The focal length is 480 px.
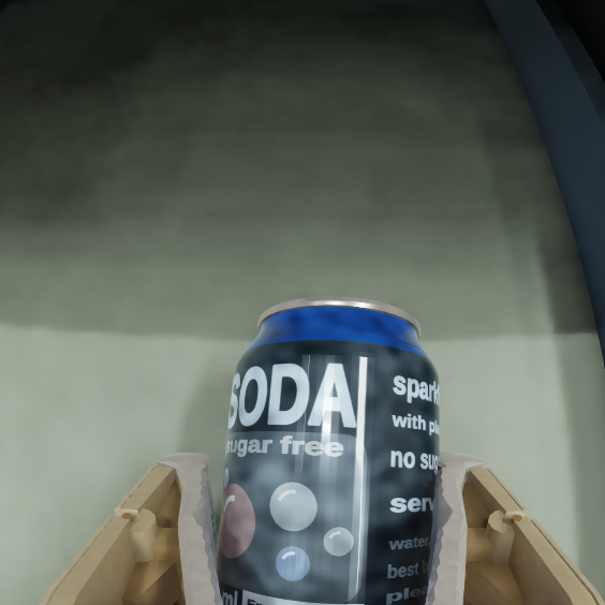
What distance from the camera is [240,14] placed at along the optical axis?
0.335 metres

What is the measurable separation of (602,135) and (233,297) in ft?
0.674

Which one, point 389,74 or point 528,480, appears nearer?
point 528,480

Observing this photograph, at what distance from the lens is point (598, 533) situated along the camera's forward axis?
174mm

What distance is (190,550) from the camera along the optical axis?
0.085 meters

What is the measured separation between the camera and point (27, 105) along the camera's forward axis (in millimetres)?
305

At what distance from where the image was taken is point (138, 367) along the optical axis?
0.220 metres

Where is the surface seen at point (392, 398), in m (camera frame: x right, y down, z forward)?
(0.023, 0.025, 0.121)

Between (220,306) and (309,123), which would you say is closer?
(220,306)

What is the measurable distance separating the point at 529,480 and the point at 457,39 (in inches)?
12.24

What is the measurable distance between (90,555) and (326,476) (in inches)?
2.27

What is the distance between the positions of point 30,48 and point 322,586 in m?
0.455

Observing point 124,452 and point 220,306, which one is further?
point 220,306

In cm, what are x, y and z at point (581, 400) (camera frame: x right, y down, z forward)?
(13.4, 5.1, 20.1)

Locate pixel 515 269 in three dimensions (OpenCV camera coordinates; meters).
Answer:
(0.111, -0.015, 0.232)

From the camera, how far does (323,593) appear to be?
0.099 metres

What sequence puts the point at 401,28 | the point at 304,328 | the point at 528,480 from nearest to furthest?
the point at 304,328, the point at 528,480, the point at 401,28

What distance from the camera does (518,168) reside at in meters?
0.259

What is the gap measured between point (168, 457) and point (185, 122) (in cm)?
22.2

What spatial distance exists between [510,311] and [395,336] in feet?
0.388

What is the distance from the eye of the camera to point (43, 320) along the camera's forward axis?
0.758ft

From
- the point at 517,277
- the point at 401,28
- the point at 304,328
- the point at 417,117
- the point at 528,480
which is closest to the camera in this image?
the point at 304,328

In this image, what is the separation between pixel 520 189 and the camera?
25.3 centimetres
